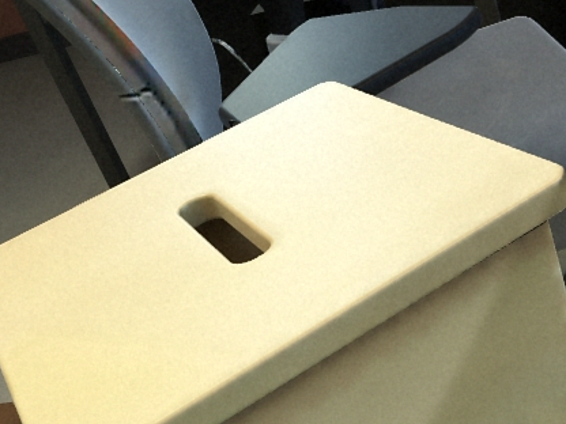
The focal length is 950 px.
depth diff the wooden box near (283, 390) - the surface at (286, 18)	-90 cm
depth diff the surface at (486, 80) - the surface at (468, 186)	87 cm
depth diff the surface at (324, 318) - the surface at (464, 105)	-86 cm
